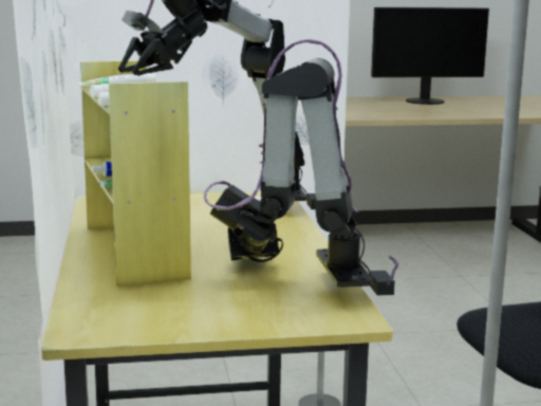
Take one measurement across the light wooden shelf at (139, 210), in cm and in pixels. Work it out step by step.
Real span ≈ 39.8 cm
Opposite edges: (134, 82), (142, 284)
Span in pixels = sqrt((142 - 134)^2 + (284 - 82)^2) = 202 px
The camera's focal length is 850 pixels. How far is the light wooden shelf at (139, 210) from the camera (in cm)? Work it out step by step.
Depth = focal length * real span / span in pixels = 850 * 39.8 / 202 = 167.5 cm
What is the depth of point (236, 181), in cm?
242.3
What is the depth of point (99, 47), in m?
2.262
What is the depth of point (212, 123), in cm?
236.4
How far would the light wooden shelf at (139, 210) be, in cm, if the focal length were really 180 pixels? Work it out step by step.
Depth = focal length * real span / span in pixels = 180 * 39.8 / 202 = 35.5 cm
